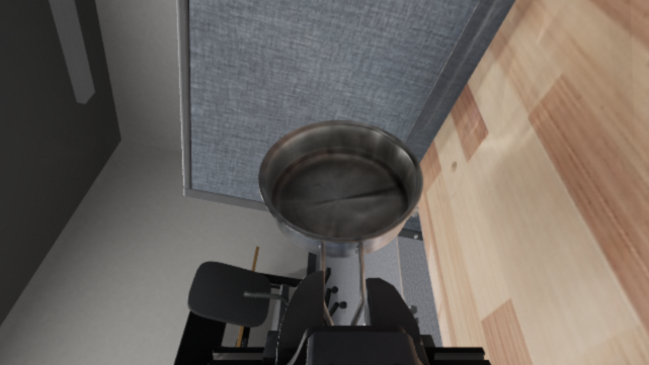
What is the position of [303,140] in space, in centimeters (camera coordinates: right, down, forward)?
(-1.4, -2.9, 25.6)

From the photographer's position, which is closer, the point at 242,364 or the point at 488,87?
the point at 242,364

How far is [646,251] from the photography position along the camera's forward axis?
13.5 cm

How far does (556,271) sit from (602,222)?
0.104 ft

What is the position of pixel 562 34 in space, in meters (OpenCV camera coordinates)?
(0.128, -0.079, 0.202)

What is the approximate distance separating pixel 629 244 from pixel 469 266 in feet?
0.357

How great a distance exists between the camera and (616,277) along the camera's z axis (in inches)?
5.67

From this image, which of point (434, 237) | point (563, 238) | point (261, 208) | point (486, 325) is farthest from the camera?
point (261, 208)

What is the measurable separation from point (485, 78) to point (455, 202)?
0.093 metres

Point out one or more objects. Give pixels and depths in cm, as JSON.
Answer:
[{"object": "silver metal pan", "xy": [377, 181], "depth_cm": 25.5}]

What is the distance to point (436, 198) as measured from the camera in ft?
1.017

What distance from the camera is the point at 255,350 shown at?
0.133 meters

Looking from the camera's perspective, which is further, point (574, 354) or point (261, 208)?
point (261, 208)

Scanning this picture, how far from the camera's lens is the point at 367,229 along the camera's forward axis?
229 millimetres

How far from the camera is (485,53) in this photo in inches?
11.01

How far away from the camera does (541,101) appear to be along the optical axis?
0.208m

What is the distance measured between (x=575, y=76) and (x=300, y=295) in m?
0.170

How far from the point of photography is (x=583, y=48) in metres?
0.185
